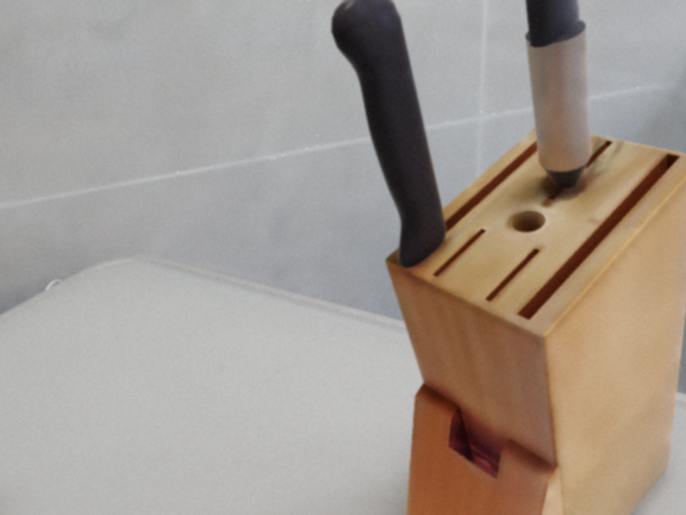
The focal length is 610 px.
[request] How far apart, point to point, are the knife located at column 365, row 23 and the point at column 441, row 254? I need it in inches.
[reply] About 3.6 inches, straight-line.
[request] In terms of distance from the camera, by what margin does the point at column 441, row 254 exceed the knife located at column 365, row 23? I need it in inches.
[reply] 2.3 inches behind.
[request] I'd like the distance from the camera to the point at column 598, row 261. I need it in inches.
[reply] Approximately 8.1 inches.
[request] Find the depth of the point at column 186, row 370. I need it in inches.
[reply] Roughly 19.1 inches from the viewpoint.
